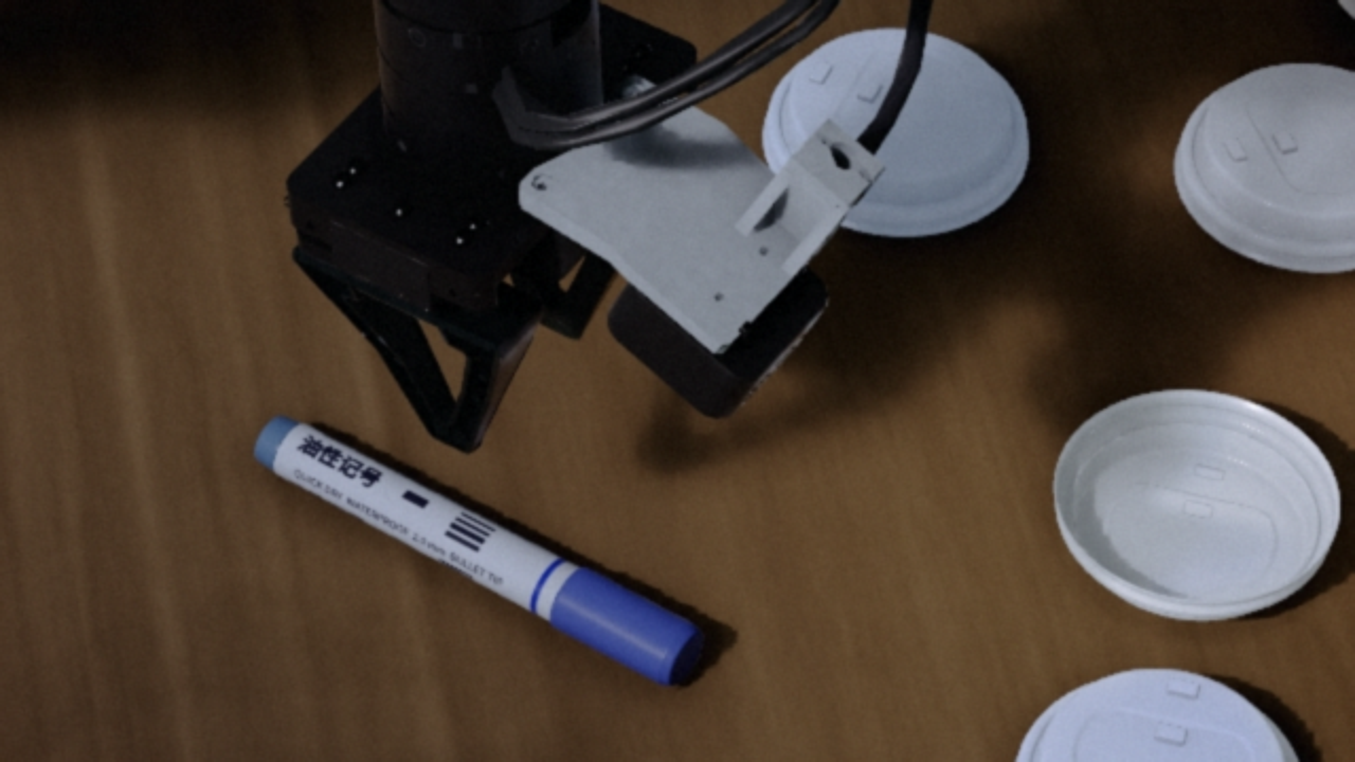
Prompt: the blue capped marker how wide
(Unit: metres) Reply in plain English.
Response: Somewhere near 0.02 m.

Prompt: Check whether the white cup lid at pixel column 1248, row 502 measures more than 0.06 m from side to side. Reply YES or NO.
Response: YES

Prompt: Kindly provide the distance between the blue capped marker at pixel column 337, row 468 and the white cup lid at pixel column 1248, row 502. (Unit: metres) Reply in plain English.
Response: approx 0.26 m

